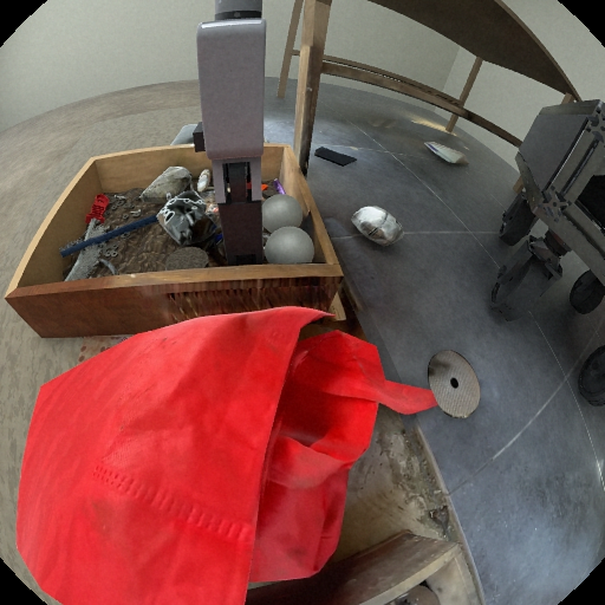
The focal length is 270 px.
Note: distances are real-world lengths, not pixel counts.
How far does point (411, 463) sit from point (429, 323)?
0.687 ft

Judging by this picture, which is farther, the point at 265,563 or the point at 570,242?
the point at 570,242

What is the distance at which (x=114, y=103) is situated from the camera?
949 mm

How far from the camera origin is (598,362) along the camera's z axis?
31.4cm

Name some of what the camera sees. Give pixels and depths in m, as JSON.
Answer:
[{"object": "red cloth bag", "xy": [246, 462], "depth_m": 0.122}, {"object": "wire brush", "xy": [77, 273], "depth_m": 0.301}, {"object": "grey cutting disc", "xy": [444, 377], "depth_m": 0.331}]

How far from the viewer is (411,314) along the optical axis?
1.281ft

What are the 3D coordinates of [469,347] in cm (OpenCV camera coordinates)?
(26.6, 7.2, 37.4)

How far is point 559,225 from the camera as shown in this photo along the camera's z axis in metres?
0.227

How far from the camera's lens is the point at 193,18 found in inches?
37.97

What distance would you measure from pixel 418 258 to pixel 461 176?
2.282 ft

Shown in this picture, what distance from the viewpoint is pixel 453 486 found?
24.5 centimetres

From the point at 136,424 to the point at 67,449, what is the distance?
0.204 feet

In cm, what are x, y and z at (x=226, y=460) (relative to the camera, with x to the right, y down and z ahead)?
(-3.8, 8.0, 11.8)

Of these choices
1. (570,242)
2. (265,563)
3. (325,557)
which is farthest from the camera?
(570,242)

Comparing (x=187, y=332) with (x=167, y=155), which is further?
(x=167, y=155)

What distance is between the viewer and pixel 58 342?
0.274 metres

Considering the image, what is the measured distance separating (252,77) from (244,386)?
206mm

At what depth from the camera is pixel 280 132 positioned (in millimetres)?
734
